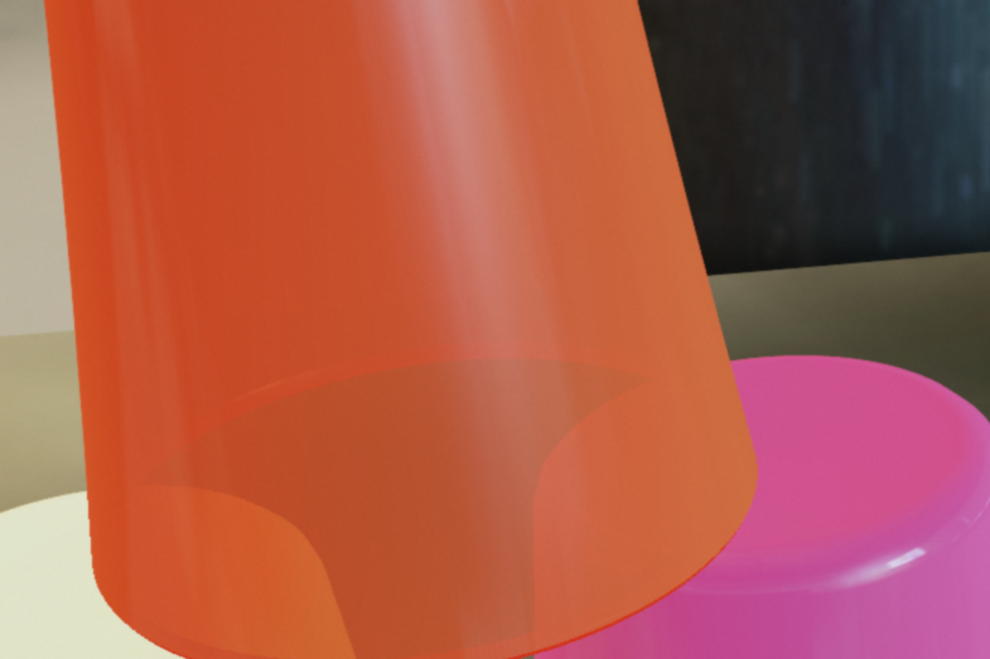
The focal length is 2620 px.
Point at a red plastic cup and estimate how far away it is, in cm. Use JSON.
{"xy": [295, 440], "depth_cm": 26.8}
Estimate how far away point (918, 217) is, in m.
0.590
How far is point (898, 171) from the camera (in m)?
0.584
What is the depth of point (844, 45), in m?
0.568
